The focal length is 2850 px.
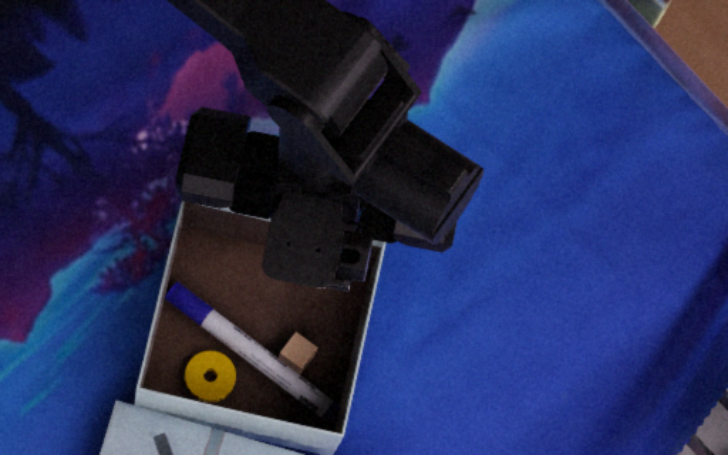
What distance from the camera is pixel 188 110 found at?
2071 millimetres

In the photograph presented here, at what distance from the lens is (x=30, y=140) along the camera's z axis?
80.78 inches

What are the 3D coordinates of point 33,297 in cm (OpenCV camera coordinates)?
(-23.4, 5.0, 201.8)

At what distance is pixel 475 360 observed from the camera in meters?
2.039

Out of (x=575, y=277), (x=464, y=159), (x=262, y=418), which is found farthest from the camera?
(x=575, y=277)

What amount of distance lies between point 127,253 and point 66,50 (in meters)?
0.160

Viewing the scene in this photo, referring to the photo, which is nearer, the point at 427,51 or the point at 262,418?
the point at 262,418

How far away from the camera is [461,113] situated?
2.092 metres

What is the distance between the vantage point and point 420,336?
204.0 cm

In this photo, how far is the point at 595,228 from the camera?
2.077 metres

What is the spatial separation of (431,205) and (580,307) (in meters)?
0.336

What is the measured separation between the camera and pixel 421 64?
6.890ft

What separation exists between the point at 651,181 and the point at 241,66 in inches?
18.38

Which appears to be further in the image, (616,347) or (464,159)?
(616,347)

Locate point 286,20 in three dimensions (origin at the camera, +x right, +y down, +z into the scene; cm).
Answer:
(-4.6, -12.4, 170.6)

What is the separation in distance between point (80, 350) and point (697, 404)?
1.449 ft

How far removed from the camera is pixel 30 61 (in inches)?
81.46
